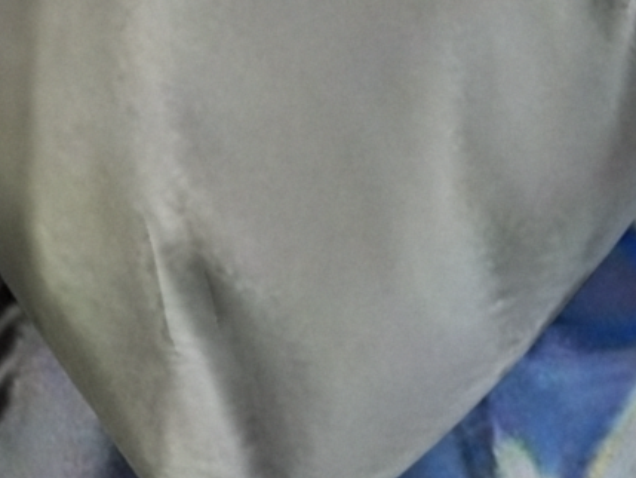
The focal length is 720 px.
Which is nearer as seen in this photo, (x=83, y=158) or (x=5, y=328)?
(x=83, y=158)

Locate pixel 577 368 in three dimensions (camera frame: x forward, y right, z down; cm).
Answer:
(25.3, 9.7, 4.7)

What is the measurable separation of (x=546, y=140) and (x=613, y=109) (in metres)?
0.03

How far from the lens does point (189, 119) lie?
19.4 centimetres

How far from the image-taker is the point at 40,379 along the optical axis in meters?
0.26

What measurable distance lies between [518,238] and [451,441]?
96 millimetres

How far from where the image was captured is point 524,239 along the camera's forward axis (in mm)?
188

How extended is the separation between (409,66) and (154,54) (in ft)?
0.23

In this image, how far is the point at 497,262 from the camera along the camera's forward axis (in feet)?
0.62

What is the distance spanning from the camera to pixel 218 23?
0.628 ft

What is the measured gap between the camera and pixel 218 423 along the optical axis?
0.20m

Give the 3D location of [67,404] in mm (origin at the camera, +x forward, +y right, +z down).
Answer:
(260, -97, 63)

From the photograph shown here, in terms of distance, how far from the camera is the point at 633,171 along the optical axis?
0.19 m

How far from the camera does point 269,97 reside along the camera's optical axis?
0.618ft

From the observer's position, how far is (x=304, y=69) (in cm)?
18.7

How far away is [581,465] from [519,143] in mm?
132

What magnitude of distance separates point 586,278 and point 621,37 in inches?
2.85

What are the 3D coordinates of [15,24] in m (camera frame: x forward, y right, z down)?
(0.207, -0.095, -0.069)
